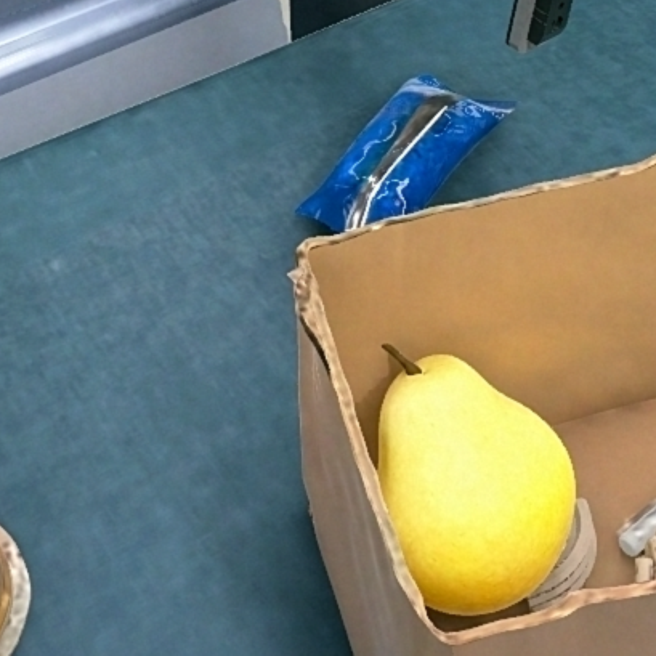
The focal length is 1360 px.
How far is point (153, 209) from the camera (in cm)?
64.2
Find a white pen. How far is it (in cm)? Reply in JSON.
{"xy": [631, 531], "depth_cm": 51.9}
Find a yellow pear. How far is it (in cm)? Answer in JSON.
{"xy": [467, 448], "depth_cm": 46.5}
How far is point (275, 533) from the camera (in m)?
0.530
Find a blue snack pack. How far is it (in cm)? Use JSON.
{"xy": [413, 125], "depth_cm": 62.7}
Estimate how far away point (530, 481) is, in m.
0.467
